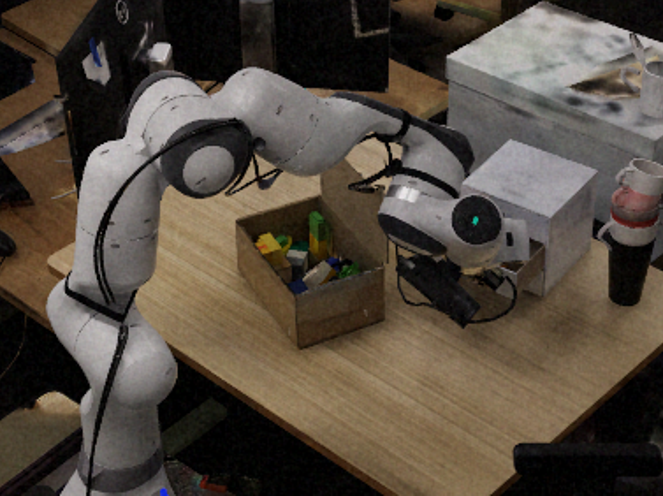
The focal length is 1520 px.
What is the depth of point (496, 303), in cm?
249.3
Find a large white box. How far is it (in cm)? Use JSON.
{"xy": [544, 51], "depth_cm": 307.1}
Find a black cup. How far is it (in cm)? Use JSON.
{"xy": [630, 275], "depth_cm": 242.6}
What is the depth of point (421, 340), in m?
2.427
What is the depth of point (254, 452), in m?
3.044
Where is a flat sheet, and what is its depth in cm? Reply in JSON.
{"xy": [604, 69], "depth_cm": 298.7}
